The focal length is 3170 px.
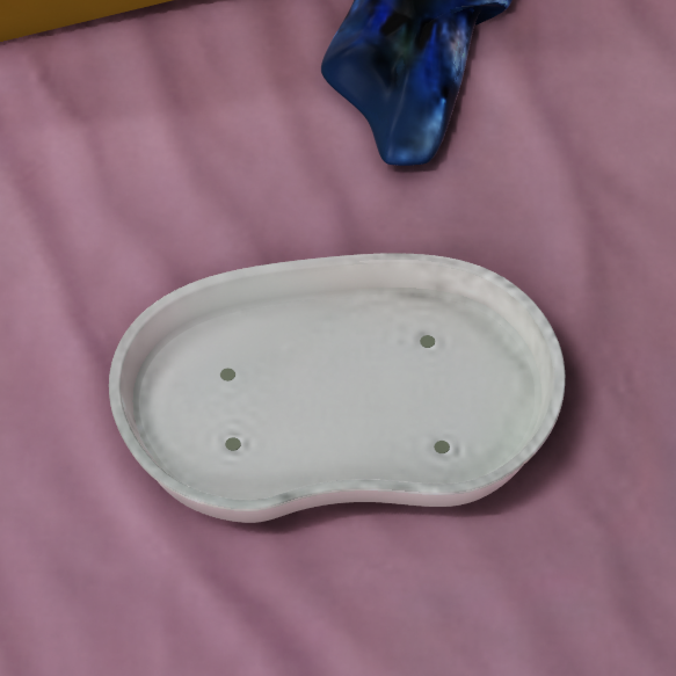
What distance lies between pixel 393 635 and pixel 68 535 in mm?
126

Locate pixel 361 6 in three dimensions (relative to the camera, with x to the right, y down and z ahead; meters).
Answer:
(0.009, -0.135, 1.297)

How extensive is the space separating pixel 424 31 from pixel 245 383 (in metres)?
0.181

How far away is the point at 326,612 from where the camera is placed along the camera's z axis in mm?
1146

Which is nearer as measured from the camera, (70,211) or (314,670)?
(314,670)

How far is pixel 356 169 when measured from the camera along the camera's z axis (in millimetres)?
1260

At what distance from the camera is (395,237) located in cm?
124.1

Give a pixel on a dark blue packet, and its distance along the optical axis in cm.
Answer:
(426, 5), 128.9 cm

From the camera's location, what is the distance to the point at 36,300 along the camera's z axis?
1.224 m

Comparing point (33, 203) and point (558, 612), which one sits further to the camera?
point (33, 203)

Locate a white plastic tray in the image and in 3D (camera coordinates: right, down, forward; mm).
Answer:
(274, 416), at (-24, 29, 1184)

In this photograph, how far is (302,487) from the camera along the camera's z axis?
3.778ft

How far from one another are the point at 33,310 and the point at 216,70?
0.449 feet

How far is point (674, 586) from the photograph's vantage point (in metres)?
1.151

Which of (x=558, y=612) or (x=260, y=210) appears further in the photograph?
(x=260, y=210)

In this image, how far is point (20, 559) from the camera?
1.159 metres

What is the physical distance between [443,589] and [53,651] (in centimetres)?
14.2

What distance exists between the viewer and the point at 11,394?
1.200 m

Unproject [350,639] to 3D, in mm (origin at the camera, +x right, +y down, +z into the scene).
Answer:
(5, 108, 1139)
